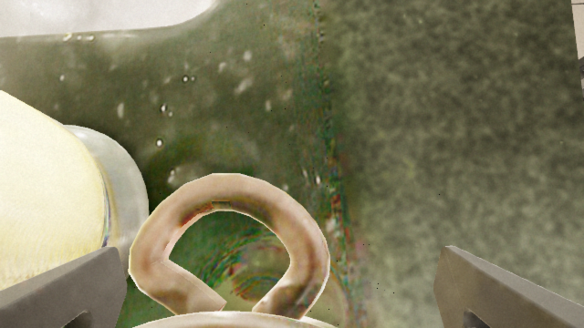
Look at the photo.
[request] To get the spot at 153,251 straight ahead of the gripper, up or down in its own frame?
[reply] down
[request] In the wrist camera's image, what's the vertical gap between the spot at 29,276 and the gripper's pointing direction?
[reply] down by 0.032 m
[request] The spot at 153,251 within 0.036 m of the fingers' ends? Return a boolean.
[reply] false
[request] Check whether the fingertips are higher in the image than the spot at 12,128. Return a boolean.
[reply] false
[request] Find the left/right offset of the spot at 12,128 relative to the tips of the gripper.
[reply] left by 0.101 m
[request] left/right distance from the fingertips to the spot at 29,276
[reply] left by 0.095 m
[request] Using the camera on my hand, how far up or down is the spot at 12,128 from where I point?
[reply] up by 0.018 m
